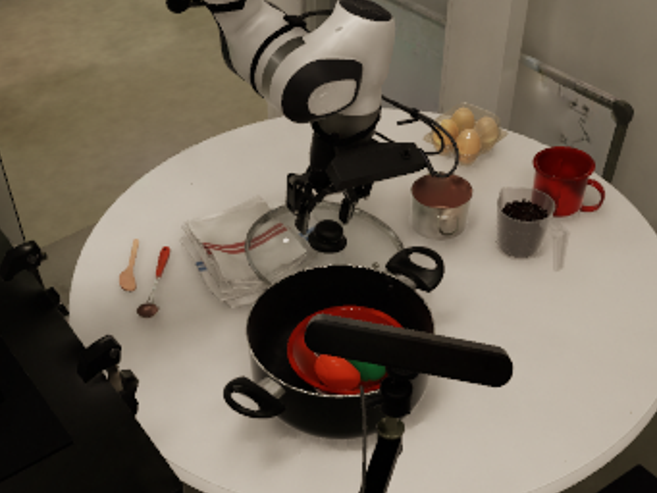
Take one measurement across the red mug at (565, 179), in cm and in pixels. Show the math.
True size ≈ 10.9 cm
Endpoints: (559, 146), (573, 213)
Size in pixels = sqrt((573 - 559)^2 + (213 - 146)^2) = 68 px
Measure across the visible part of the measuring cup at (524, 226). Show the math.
True size ≈ 10.4 cm
Endpoints: (497, 222), (569, 234)
Size in pixels = sqrt((569 - 497)^2 + (234 - 222)^2) = 73 px
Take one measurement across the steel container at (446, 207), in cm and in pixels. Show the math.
True size ≈ 8.9 cm
Endpoints: (410, 207), (470, 207)
Size in pixels = 470 - 410 = 60 px
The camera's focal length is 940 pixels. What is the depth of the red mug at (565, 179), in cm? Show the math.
Distance = focal length * true size / size in pixels = 940 * 10.9 / 68 = 150.7 cm
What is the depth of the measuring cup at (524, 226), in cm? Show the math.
Distance = focal length * true size / size in pixels = 940 * 10.4 / 73 = 133.9 cm
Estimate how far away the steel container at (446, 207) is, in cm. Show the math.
Distance = focal length * true size / size in pixels = 940 * 8.9 / 60 = 139.4 cm
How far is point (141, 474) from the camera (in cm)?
100.3
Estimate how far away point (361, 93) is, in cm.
119.5
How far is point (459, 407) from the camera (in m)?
1.240
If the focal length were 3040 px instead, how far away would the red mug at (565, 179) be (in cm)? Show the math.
Distance = focal length * true size / size in pixels = 3040 * 10.9 / 68 = 487.3 cm
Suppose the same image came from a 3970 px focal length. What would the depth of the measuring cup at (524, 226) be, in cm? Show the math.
Distance = focal length * true size / size in pixels = 3970 * 10.4 / 73 = 565.6 cm
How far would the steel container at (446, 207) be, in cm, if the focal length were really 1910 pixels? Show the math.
Distance = focal length * true size / size in pixels = 1910 * 8.9 / 60 = 283.3 cm
